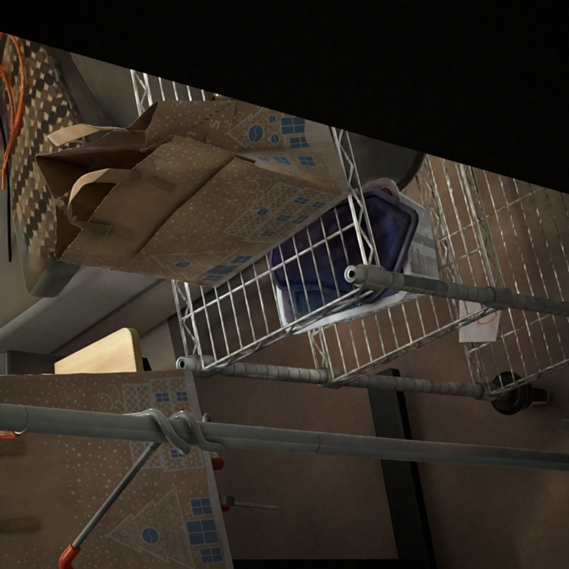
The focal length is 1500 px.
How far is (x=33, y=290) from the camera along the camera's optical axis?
347.7 centimetres

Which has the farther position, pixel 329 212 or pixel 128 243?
pixel 329 212

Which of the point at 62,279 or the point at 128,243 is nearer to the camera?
the point at 128,243

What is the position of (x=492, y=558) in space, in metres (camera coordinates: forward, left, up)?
(3.132, -0.432, -0.571)

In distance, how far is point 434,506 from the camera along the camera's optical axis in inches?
128.11

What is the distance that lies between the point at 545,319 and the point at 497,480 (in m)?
0.354

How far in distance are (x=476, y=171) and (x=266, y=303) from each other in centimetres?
68.6

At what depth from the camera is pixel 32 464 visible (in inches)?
80.17

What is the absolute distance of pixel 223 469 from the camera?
3.733 meters

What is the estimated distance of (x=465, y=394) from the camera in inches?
112.68

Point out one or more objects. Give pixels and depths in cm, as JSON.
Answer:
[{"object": "brown paper bag", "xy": [188, 176], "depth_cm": 207.3}, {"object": "wire rack", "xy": [502, 395], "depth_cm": 294.2}, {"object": "pole stand", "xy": [218, 439], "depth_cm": 177.5}]

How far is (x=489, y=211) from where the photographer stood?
324.5 centimetres

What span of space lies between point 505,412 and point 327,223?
0.733 metres

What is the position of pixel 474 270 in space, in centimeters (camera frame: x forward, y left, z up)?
(325.6, -41.1, 3.1)

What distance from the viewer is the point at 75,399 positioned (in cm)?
208.8

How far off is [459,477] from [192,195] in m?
1.330

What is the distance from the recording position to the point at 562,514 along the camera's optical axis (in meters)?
3.024

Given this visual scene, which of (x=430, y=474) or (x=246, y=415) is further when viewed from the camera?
(x=246, y=415)
